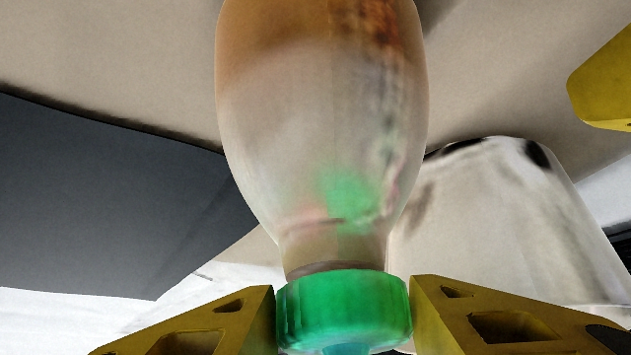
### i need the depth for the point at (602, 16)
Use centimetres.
14.8 cm.

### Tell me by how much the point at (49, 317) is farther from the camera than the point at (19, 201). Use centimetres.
23.3 cm.

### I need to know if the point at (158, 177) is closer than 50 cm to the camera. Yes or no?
Yes.

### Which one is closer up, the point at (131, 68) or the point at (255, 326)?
The point at (255, 326).

